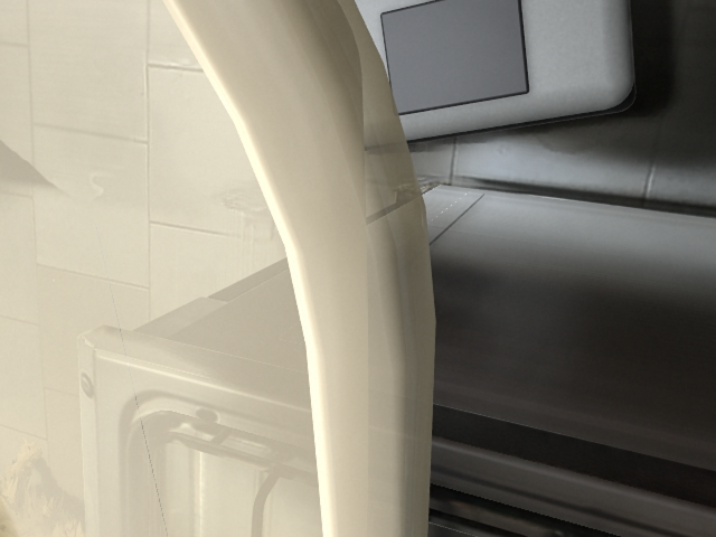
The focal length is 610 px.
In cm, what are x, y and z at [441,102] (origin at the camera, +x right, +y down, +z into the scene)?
(12.2, -24.4, 89.2)

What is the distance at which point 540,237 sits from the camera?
2.194ft

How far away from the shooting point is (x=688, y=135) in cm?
97.2

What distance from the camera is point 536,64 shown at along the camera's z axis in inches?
33.26

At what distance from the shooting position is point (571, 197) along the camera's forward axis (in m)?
1.052

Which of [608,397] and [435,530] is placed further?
[608,397]

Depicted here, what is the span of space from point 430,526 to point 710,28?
0.962 meters

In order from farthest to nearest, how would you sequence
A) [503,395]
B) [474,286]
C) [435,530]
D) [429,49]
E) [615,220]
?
[429,49] > [615,220] > [474,286] > [503,395] > [435,530]

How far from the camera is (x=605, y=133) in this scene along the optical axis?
1.011 m

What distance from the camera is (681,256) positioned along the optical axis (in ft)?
2.079

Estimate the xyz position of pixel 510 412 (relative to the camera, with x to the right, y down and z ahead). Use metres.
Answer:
(0.071, 0.067, 0.283)

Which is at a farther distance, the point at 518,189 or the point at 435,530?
the point at 518,189

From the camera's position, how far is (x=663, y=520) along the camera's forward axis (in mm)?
223

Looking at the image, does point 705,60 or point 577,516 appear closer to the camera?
point 577,516

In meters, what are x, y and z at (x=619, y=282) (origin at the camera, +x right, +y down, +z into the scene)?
(0.223, 0.012, 0.518)

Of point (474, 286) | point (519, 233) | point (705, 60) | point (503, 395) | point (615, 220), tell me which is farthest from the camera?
point (705, 60)

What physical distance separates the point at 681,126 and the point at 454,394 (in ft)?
2.867

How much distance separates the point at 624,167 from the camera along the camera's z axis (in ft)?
3.325

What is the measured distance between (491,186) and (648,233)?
382 millimetres

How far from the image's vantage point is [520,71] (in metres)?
0.847

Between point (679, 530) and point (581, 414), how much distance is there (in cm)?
7.1

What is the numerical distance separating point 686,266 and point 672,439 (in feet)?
1.233

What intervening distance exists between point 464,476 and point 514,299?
22.4cm
